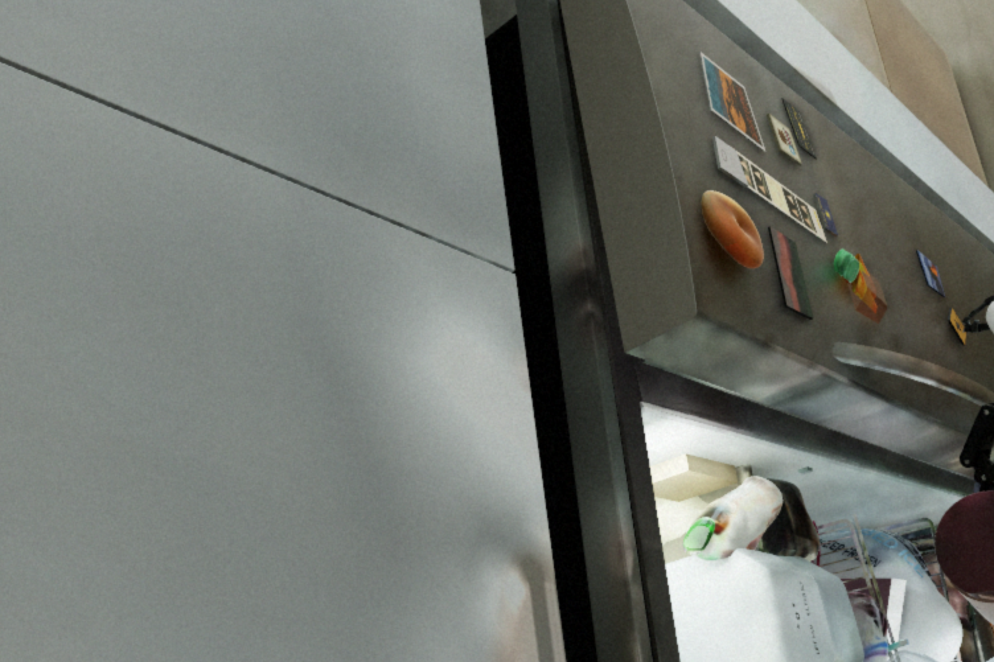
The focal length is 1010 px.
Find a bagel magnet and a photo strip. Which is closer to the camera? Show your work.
Bagel magnet: pixel (735, 235), depth ≈ 102.2 cm
Photo strip: pixel (759, 177), depth ≈ 119.7 cm
Comparison: 102.2 < 119.7
Closer to the camera: bagel magnet
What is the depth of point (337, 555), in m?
0.75
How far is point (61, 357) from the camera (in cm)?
64.2
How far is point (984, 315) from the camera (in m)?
1.77
